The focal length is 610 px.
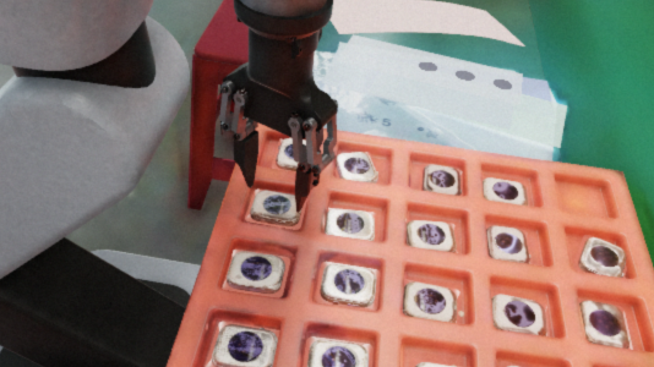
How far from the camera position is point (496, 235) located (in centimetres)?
56.5

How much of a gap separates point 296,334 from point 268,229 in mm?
110

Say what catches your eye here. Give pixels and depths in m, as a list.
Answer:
- flat sheet (392, 91): 0.752 m
- red tray (552, 224): 0.578 m
- pale pink strip (352, 12): 0.890 m
- watch (508, 312): 0.502 m

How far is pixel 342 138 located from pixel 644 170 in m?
0.351

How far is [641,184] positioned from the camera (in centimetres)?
67.7

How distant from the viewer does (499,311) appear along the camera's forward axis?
1.649 feet

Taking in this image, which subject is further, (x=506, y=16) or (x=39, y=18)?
(x=506, y=16)

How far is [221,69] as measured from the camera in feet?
4.404

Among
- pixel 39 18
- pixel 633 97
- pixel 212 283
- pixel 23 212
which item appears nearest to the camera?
pixel 39 18

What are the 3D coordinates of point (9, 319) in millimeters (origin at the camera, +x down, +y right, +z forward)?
(178, -413, 804)

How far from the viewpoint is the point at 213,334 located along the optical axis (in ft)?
1.558

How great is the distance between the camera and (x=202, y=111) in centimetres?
141.9

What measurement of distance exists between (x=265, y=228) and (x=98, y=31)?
209mm

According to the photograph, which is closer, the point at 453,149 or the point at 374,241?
the point at 374,241

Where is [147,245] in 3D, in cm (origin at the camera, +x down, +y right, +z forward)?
(15.2, -44.1, 151.6)

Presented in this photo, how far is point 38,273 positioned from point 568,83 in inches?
29.44

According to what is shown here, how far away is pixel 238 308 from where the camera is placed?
1.571ft

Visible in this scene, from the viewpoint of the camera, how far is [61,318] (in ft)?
2.653
